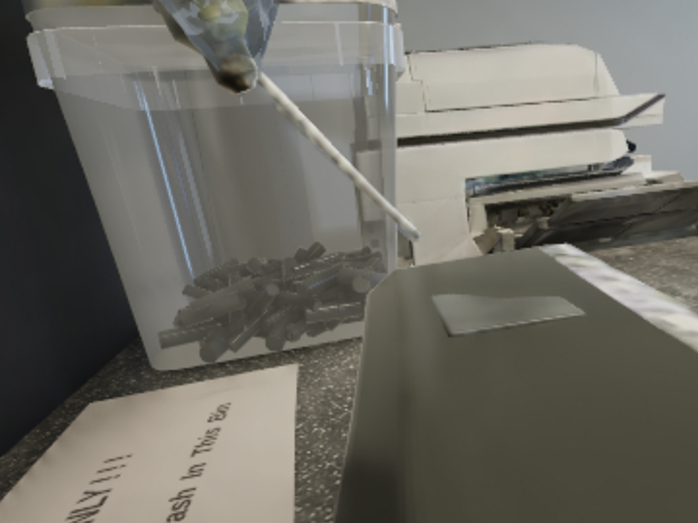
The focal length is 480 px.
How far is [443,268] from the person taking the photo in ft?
0.493

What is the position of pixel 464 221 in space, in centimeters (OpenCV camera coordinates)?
(21.8, -7.4, 85.9)

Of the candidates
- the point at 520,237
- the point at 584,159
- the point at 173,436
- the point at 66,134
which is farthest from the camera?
the point at 584,159

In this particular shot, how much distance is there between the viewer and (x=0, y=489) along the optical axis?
0.269 m

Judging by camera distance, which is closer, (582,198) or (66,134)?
(66,134)

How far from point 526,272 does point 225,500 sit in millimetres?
163

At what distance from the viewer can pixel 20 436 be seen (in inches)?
12.49

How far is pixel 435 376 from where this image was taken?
0.081 meters

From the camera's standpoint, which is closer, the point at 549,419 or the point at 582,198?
the point at 549,419

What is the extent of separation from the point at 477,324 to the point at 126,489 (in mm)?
207

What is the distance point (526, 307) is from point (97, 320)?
38.5 cm

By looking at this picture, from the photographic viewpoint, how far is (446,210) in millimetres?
855

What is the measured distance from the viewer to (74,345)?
1.252 feet

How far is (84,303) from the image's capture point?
0.401 m

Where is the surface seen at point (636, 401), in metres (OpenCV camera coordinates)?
(0.040, 0.019, 0.061)

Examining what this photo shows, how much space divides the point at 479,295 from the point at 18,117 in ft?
1.140

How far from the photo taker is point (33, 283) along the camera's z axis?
347mm
